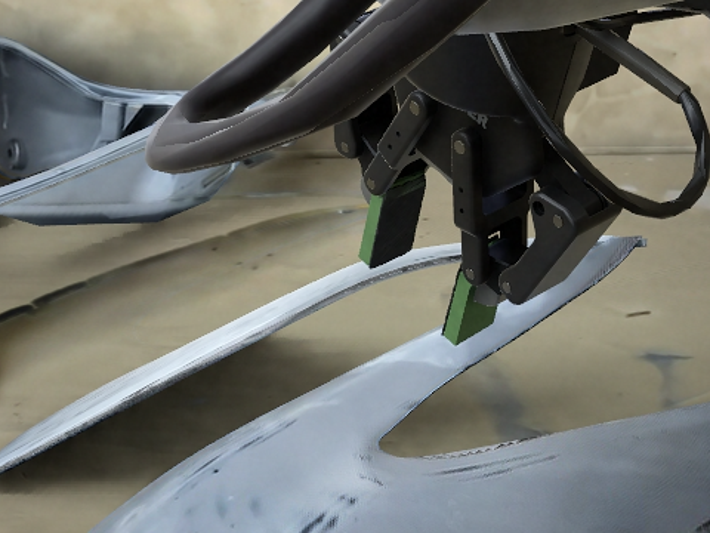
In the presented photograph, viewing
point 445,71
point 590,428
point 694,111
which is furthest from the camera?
point 590,428

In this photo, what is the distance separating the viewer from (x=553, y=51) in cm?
57.6

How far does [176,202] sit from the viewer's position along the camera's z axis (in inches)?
43.24

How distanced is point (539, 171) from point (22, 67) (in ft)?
1.93

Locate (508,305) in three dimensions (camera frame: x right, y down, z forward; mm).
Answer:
(72, 18, 779)

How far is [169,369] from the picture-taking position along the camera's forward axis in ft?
2.74

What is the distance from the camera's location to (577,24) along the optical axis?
55.4cm

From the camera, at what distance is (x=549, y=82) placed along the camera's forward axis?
1.923ft

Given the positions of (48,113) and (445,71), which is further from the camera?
(48,113)

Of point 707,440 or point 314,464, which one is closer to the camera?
point 314,464

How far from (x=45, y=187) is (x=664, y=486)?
451mm

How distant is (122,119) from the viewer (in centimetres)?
111.0

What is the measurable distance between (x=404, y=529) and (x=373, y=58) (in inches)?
13.74

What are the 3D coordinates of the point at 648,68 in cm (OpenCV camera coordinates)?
(9.8, -6.6, 55.5)

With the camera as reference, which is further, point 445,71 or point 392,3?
point 445,71

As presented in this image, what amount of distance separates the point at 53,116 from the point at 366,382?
461 millimetres

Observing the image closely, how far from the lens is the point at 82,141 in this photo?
1124mm

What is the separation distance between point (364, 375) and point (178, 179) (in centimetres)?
37.9

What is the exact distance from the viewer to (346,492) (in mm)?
706

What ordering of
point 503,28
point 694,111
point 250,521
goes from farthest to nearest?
1. point 250,521
2. point 694,111
3. point 503,28

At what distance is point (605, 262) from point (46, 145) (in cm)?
47.2

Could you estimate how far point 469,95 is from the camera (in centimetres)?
58.6

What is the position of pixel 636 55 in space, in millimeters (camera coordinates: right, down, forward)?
(95, -71, 559)
